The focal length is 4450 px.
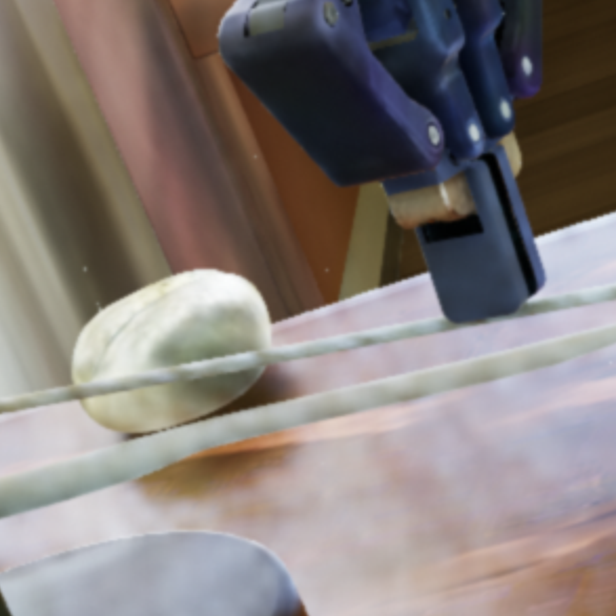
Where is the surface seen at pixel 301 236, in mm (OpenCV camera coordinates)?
(-3, -32, 2006)

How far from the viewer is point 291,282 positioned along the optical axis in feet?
6.276

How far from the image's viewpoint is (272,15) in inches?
39.86

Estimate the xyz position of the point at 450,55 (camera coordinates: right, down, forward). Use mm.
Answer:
(34, -59, 1050)

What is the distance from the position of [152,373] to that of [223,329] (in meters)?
0.033

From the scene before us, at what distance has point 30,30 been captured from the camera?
6.795ft

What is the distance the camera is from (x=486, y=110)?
107.0 centimetres

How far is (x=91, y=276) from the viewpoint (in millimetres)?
2029

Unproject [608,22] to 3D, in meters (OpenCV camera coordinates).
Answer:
(0.202, -0.192, 3.004)

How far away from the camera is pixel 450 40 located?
104.8 cm

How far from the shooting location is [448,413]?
1108mm

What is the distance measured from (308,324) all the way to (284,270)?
27.69 inches

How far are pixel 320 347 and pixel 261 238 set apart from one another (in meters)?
0.779

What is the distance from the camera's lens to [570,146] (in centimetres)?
281.4

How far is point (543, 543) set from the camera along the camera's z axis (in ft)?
3.323
